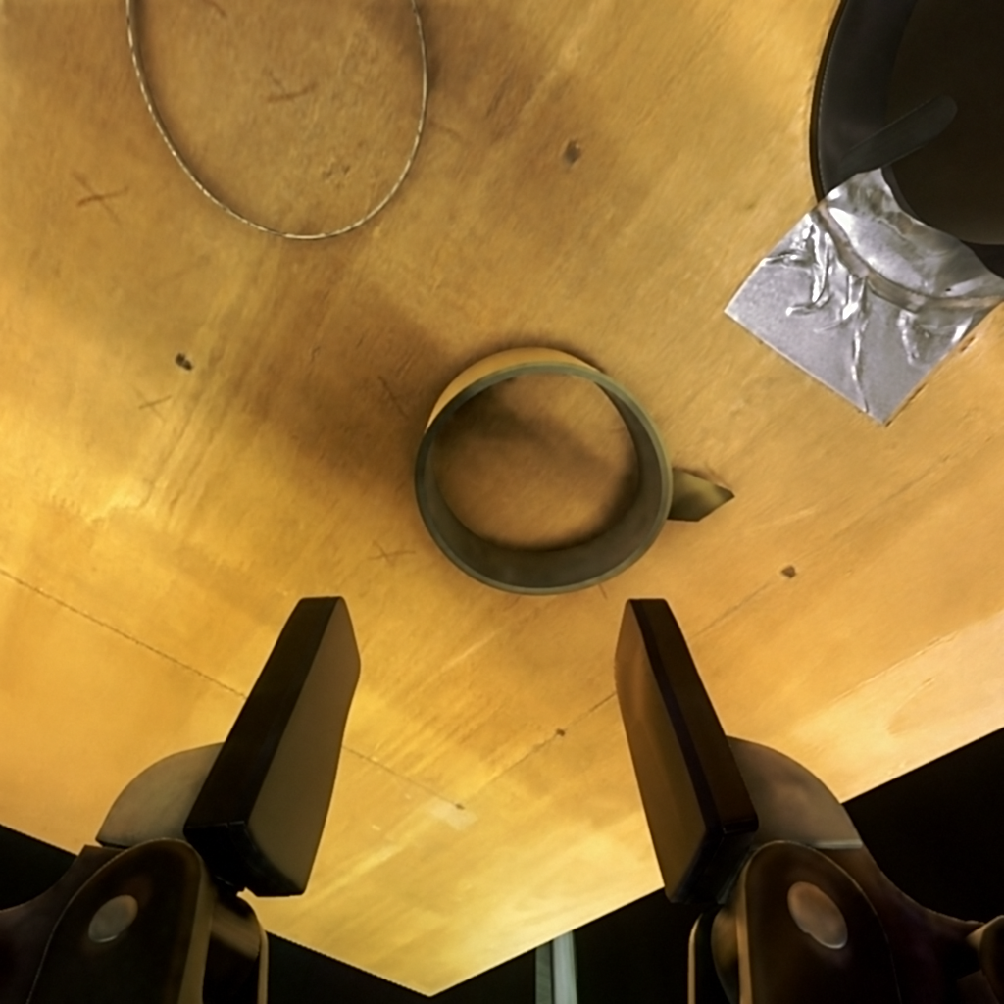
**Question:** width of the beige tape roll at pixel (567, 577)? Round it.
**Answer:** 8 cm.

